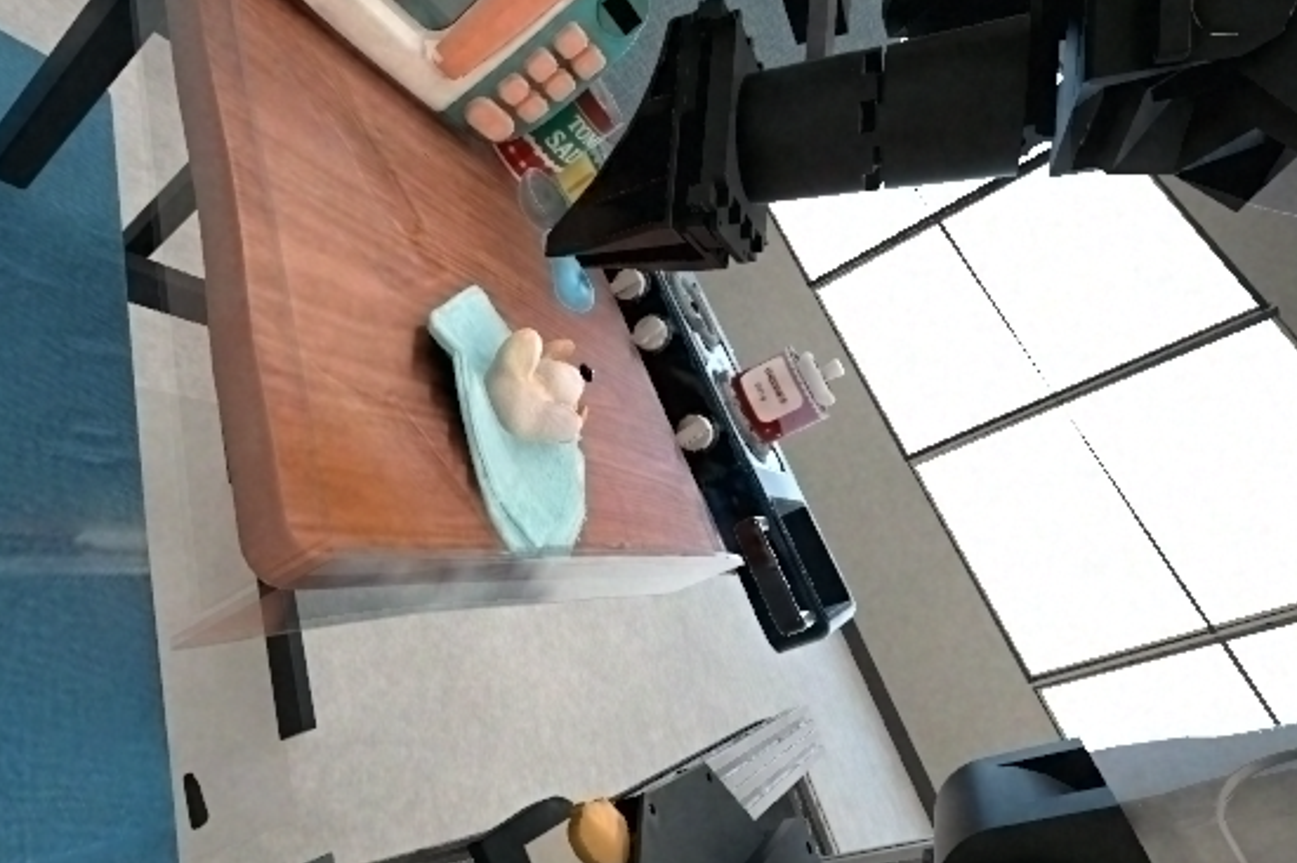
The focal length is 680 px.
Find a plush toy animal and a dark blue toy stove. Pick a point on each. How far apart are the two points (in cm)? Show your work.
Plush toy animal: pixel (519, 385), depth: about 28.6 cm
Dark blue toy stove: pixel (774, 531), depth: about 49.6 cm
Offset across the image: about 20.1 cm
Depth offset = 49.6 - 28.6 = 21.0 cm
Total distance = sqrt(offset across the image^2 + depth offset^2) = sqrt(20.1^2 + 21.0^2) = 29.1 cm
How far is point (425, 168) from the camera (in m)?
0.38
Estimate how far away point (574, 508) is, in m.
0.32
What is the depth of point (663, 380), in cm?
54.8
